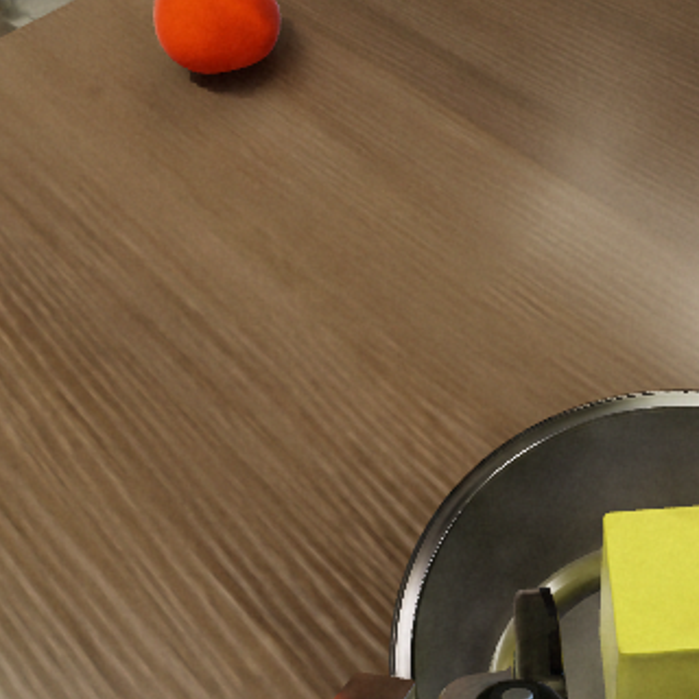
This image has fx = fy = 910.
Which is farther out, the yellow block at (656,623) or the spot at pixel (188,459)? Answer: The spot at pixel (188,459).
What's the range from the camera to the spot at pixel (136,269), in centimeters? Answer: 33.6 cm, roughly.
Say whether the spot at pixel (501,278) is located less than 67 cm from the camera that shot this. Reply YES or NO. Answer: YES
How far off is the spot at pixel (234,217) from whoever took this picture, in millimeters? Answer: I'd estimate 344 mm.
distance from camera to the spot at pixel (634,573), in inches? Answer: It's roughly 6.3 in from the lens.
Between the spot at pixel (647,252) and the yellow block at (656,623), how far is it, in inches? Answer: They're about 6.7 in apart.
